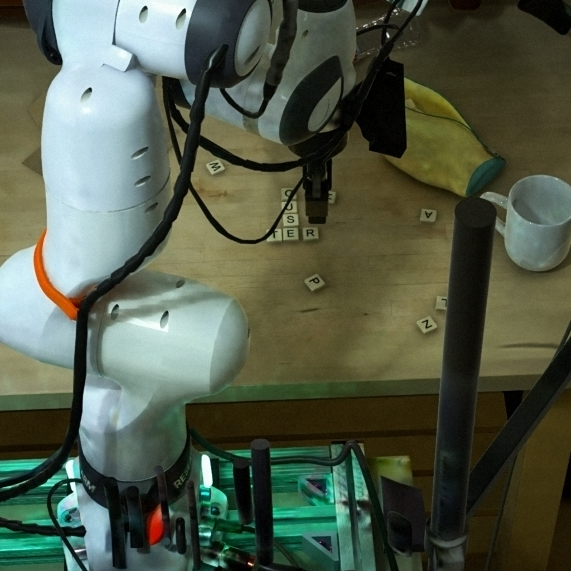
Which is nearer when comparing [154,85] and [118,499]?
[154,85]

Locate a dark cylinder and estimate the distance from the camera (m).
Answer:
(260, 508), 1.625 m

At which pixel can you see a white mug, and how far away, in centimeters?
(534, 201), 208.5 centimeters

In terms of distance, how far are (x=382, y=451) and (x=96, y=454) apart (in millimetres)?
968

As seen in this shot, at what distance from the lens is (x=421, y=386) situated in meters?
2.00

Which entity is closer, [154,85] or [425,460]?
[154,85]

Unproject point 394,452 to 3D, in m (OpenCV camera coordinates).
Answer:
(0.167, 0.256, 2.644)

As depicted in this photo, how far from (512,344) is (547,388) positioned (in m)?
0.45

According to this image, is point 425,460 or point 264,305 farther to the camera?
point 425,460

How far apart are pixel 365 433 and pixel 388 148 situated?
32.56 inches

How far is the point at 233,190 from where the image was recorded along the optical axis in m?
2.18

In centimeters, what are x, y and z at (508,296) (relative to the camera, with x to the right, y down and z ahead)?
(26.6, 1.4, 206.5)

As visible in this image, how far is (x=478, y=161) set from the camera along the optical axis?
2.15m

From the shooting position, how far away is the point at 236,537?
1902 millimetres

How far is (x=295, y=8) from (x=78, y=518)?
2.127 feet

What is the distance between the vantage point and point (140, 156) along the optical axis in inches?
56.87

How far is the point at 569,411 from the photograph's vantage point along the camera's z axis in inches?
84.14

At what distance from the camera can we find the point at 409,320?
80.52 inches

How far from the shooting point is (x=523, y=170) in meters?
2.19
